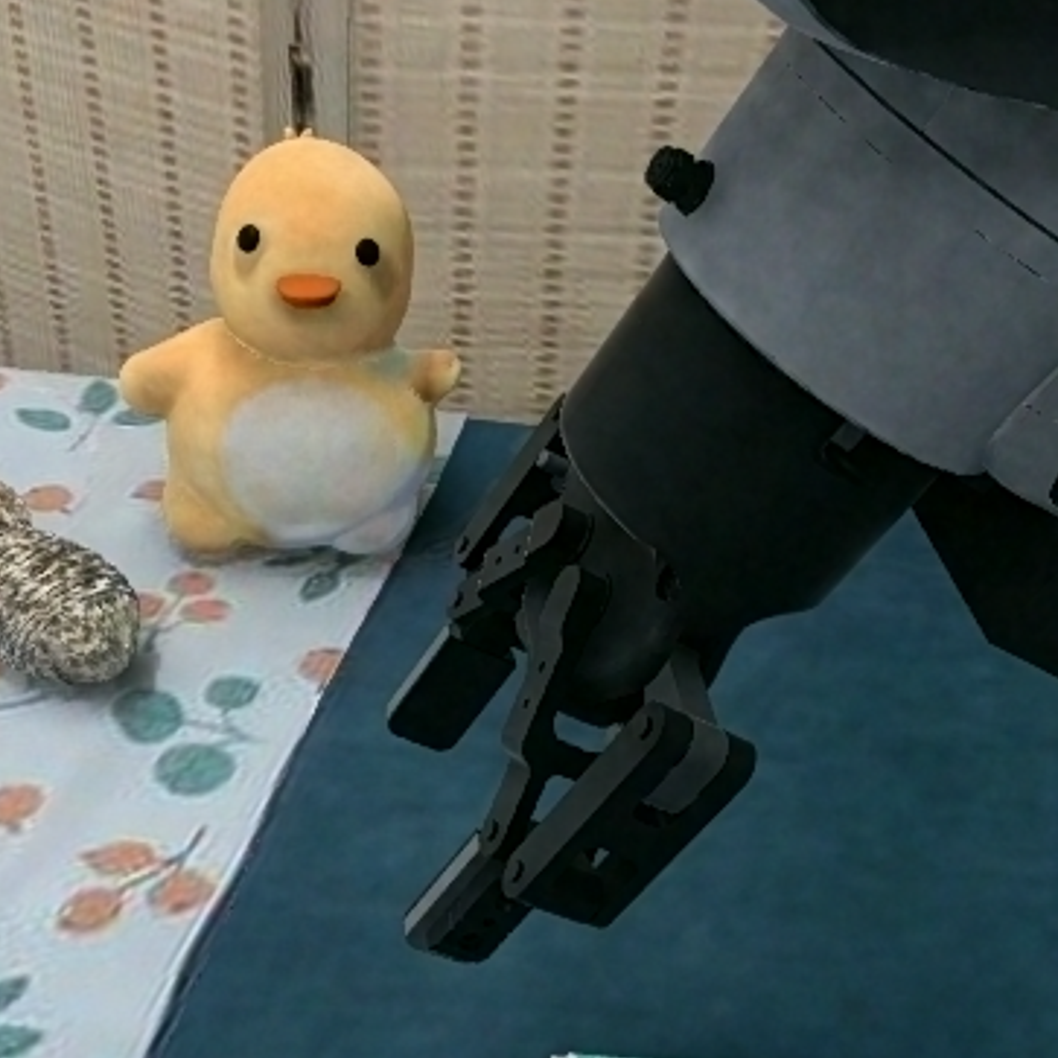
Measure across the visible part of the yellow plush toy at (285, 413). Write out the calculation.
True span ≈ 18.1 cm
Edge pixels: (203, 553), (407, 211)
Span in pixels = √((407 − 203)² + (553 − 211)²) = 398 px
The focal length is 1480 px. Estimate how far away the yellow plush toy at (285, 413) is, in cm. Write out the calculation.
Distance from the camera = focal length × true span / span in pixels = 1480 × 18.1 / 398 = 67.3 cm
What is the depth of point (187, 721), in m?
0.612
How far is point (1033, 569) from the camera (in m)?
0.312
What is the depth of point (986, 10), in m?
0.192
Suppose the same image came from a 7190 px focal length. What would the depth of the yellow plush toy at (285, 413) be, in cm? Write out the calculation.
Distance from the camera = focal length × true span / span in pixels = 7190 × 18.1 / 398 = 327.0 cm
